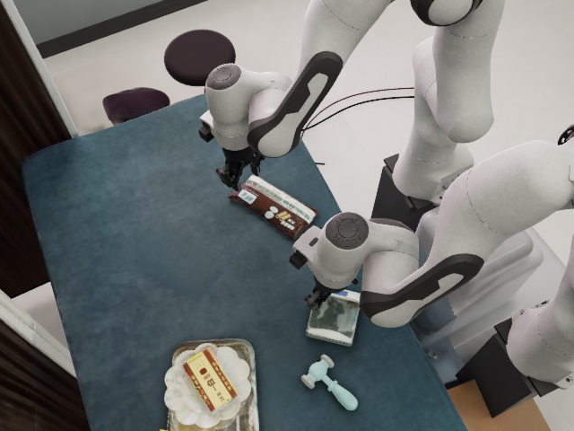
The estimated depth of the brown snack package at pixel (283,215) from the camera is 4.7 feet.
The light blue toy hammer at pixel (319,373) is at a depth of 4.0 feet.
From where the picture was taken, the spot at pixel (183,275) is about 4.5 feet away.
